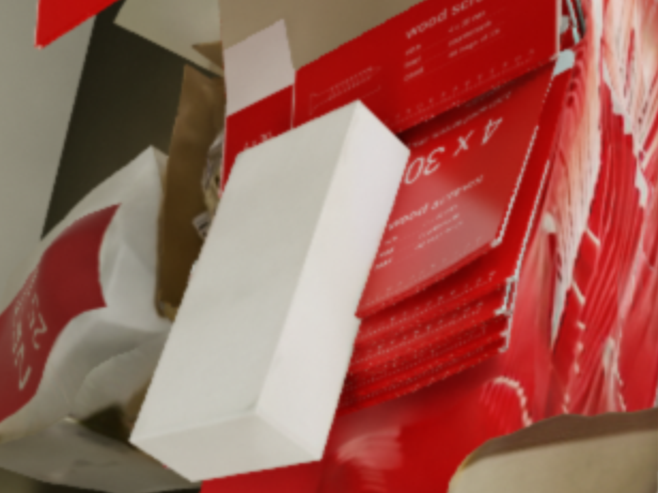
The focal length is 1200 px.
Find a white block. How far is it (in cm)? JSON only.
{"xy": [289, 327], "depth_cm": 69.8}
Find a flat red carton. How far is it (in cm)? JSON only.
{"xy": [432, 227], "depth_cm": 72.4}
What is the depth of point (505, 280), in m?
0.643
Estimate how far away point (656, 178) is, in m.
0.816
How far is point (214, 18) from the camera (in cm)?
214.9
